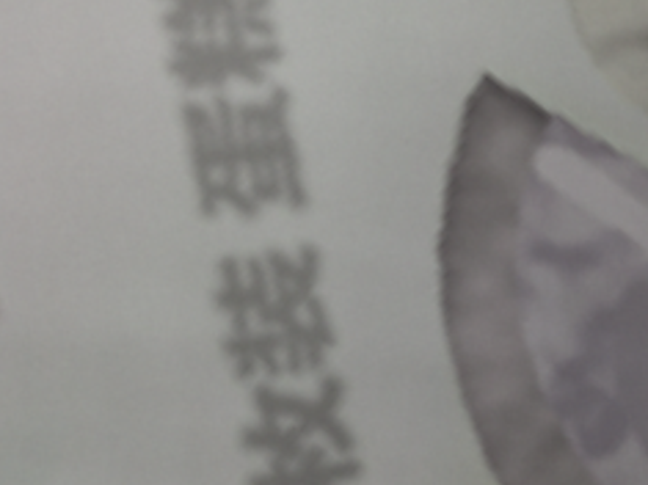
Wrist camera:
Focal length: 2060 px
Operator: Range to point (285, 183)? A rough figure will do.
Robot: Estimated at 12 cm.
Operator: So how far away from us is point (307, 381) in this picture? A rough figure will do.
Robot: Somewhere near 12 cm.
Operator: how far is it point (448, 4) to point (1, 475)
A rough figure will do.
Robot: ~4 cm
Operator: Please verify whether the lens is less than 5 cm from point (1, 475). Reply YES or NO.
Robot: NO
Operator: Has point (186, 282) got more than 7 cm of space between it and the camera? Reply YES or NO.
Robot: YES
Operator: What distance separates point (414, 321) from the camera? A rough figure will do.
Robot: It's 12 cm away.
